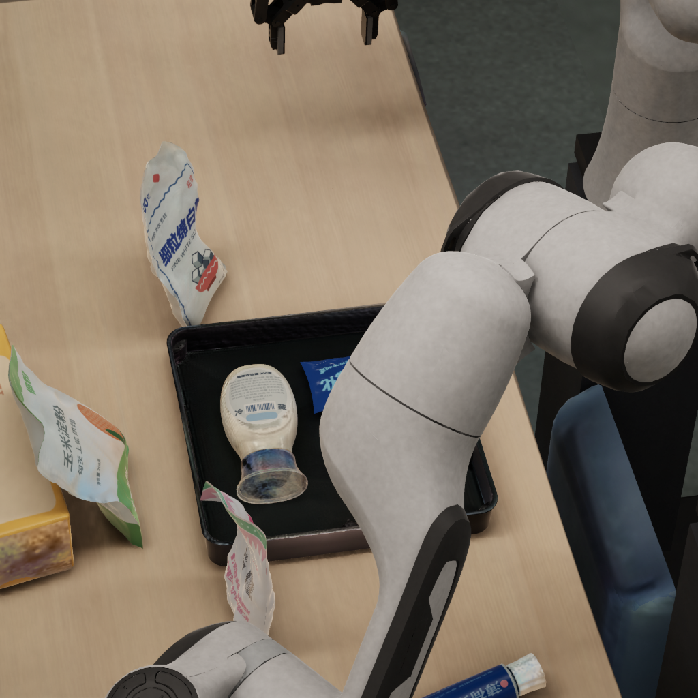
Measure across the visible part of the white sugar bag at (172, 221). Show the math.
Actual size ≈ 17.0 cm
Endpoints: (152, 158), (203, 315)
Size in the image = √((203 - 152)² + (315 - 158)²) = 165 px
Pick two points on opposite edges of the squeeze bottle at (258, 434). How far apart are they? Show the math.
Actual size ≈ 6.6 cm
Endpoints: (228, 439), (297, 428)
Size in the image = √((297 - 228)² + (439 - 428)²) = 70 px
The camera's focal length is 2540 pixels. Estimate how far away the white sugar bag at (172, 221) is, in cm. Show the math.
Distance from the camera = focal length × actual size / size in the image = 2540 × 17.0 / 165 = 261.7 cm
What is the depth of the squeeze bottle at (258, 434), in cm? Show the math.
Distance from the camera = focal length × actual size / size in the image = 2540 × 6.6 / 70 = 239.5 cm
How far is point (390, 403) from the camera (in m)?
1.781
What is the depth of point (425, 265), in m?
1.803
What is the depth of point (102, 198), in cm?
265.5
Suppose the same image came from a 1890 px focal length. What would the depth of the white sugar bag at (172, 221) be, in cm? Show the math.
Distance from the camera = focal length × actual size / size in the image = 1890 × 17.0 / 165 = 194.7 cm
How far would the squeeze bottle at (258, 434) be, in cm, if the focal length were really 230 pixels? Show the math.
Distance from the camera = focal length × actual size / size in the image = 230 × 6.6 / 70 = 21.7 cm
